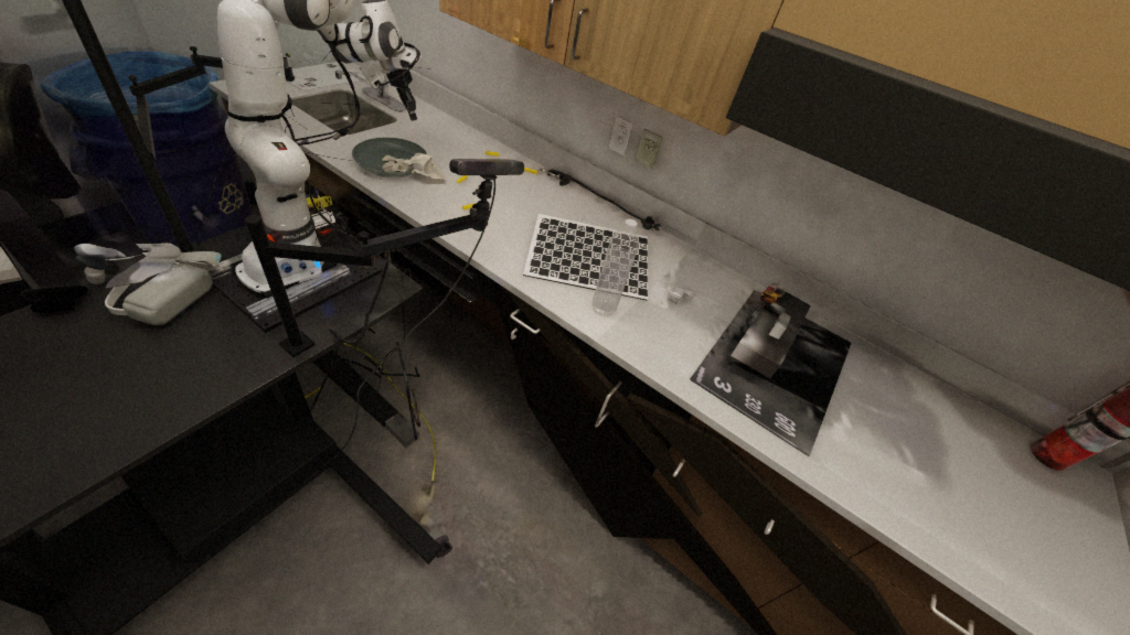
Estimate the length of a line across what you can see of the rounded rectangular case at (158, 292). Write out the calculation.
Physical span ≈ 21.3 cm
Opposite edges: (153, 325), (168, 243)
Apparent span = √((168 - 153)² + (325 - 243)²) = 83 px
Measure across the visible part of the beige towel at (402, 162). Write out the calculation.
Physical span ≈ 19.9 cm
Opposite edges: (381, 159), (439, 168)
Apparent span = √((439 - 381)² + (168 - 159)²) = 59 px
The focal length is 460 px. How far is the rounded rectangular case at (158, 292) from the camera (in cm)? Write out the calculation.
Depth = focal length × physical span / apparent span = 460 × 21.3 / 83 = 118.0 cm
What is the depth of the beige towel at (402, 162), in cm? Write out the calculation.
Depth = focal length × physical span / apparent span = 460 × 19.9 / 59 = 155.2 cm
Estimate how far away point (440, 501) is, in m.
1.71
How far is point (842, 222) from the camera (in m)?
1.31
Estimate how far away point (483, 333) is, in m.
2.32
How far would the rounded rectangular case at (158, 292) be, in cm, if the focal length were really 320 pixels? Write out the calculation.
Depth = focal length × physical span / apparent span = 320 × 21.3 / 83 = 82.1 cm
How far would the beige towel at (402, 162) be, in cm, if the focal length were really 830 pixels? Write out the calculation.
Depth = focal length × physical span / apparent span = 830 × 19.9 / 59 = 279.9 cm
